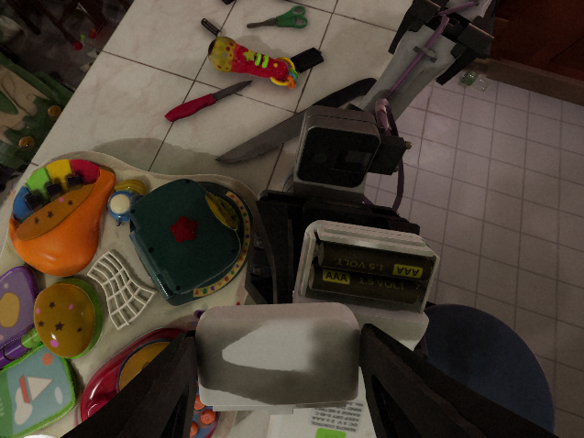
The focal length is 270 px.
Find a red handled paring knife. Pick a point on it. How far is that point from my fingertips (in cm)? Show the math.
Where the fingertips would meet: pixel (277, 344), depth ≈ 9.0 cm
Red handled paring knife: pixel (204, 100), depth ≈ 50.5 cm
Ahead = object depth - fingertip depth = 50.5 - 9.0 = 41.5 cm
Right of the fingertips ≈ -11.0 cm
Down from the fingertips ≈ -20.9 cm
Straight-line distance = √(ahead² + right² + down²) = √(41.5² + (-11.0)² + (-20.9)²) = 47.7 cm
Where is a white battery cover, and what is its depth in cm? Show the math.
Location: (276, 346)
Edge pixels: (197, 362), (359, 356)
Size in the image = √((359 - 197)² + (362 - 356)²) = 162 px
Physical size ≈ 5.1 cm
Distance = focal length × physical size / size in the image = 270 × 5.1 / 162 = 8.5 cm
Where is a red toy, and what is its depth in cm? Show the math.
Location: (277, 70)
Edge pixels: (208, 48), (297, 80)
Size in the image = √((297 - 208)² + (80 - 48)²) = 95 px
Physical size ≈ 17.0 cm
Distance = focal length × physical size / size in the image = 270 × 17.0 / 95 = 48.3 cm
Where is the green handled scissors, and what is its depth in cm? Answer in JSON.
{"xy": [288, 22], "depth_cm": 56.1}
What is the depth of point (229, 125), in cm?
50.4
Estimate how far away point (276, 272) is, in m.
0.138
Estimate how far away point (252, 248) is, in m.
0.179
